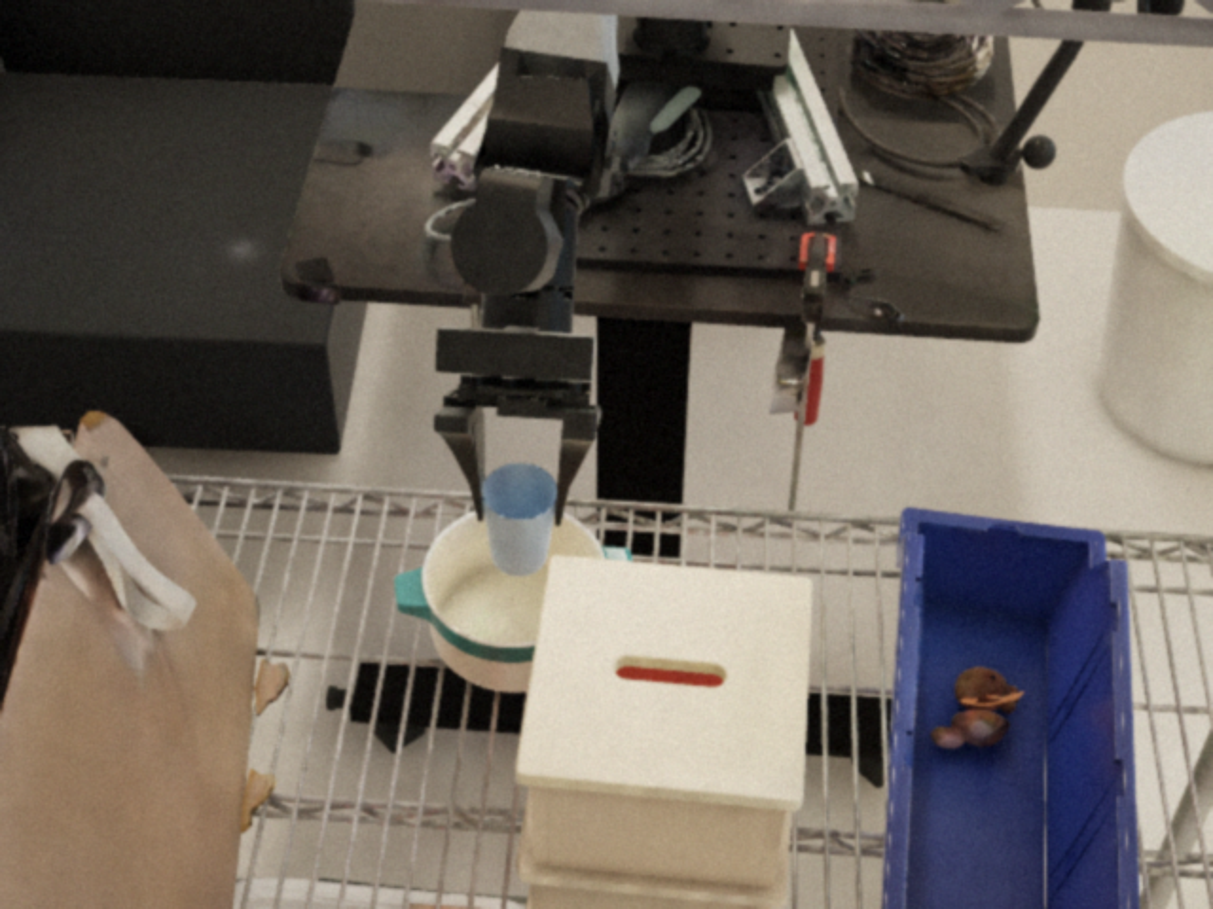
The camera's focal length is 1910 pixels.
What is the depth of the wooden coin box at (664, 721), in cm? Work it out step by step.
Physical size ≈ 18.3 cm
Endpoints: (649, 895), (679, 566)
Apparent size = √((679 - 649)² + (895 - 566)²) = 330 px
Distance from the camera = focal length × physical size / apparent size = 1910 × 18.3 / 330 = 105.9 cm
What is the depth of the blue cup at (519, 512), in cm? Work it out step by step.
Physical size ≈ 7.6 cm
Endpoints: (519, 462), (519, 575)
Apparent size = 575 - 462 = 113 px
Distance from the camera = focal length × physical size / apparent size = 1910 × 7.6 / 113 = 128.5 cm
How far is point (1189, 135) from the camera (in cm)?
233.3
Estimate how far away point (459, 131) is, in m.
1.568
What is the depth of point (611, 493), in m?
1.785
